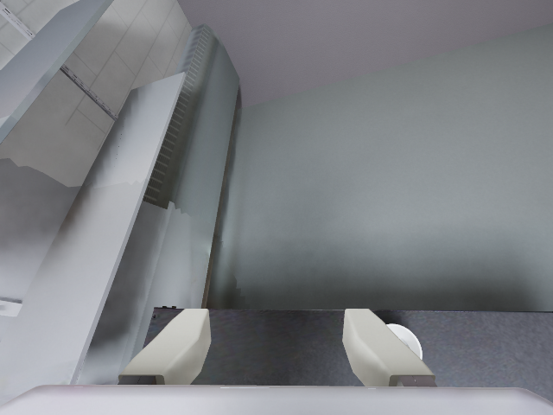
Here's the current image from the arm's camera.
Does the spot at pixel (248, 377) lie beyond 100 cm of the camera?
No
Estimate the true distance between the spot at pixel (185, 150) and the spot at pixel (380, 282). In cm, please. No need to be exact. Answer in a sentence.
The straight-line distance between the spot at pixel (185, 150) and the spot at pixel (380, 282) is 122 cm.
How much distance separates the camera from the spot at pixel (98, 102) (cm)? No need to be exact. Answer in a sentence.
As far as I can tell, the spot at pixel (98, 102) is 107 cm from the camera.
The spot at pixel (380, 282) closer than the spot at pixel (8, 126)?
No
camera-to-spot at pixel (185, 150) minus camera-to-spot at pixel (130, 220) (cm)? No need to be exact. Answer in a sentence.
The spot at pixel (185, 150) is more remote from the camera than the spot at pixel (130, 220) by 57 cm.
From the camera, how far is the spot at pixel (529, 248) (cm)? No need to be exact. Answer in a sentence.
The spot at pixel (529, 248) appears at a camera distance of 121 cm.
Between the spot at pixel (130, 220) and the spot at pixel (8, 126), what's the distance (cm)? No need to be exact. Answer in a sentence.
The real-world distance between the spot at pixel (130, 220) and the spot at pixel (8, 126) is approximately 34 cm.
